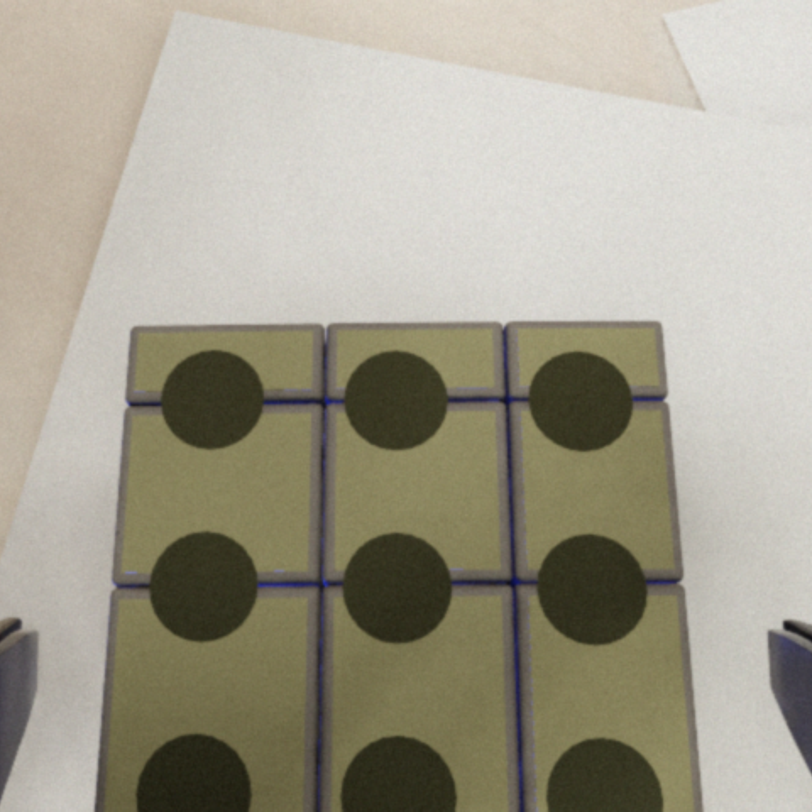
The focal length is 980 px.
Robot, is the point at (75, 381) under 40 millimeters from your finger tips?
nope
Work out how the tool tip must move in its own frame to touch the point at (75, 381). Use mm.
left 51 millimeters, then up 27 millimeters, then forward 53 millimeters
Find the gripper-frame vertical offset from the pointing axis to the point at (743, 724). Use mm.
down 21 millimeters
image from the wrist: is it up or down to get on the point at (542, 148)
up
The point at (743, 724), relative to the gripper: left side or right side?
right
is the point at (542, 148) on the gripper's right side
yep
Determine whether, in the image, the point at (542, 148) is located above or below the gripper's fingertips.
above
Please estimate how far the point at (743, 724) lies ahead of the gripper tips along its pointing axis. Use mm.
27 millimeters
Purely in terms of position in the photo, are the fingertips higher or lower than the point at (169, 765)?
higher
